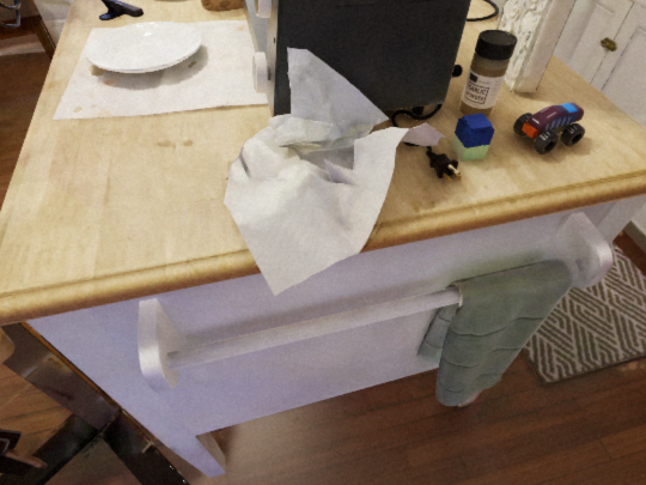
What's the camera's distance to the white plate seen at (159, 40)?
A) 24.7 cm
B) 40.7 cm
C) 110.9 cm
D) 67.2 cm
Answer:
D)
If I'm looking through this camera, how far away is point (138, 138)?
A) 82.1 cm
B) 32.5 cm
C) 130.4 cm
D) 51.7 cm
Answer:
D)
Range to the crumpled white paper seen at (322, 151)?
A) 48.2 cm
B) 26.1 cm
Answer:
A)
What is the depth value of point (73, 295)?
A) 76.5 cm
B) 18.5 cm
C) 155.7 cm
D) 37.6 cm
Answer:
D)
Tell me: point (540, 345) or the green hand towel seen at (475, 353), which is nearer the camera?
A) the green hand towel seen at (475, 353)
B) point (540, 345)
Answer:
A)
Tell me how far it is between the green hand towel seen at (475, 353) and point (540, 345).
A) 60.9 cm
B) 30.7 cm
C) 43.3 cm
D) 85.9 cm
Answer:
D)
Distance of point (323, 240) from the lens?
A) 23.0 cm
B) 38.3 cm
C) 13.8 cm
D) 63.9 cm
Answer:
B)
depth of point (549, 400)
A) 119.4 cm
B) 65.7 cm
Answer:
A)
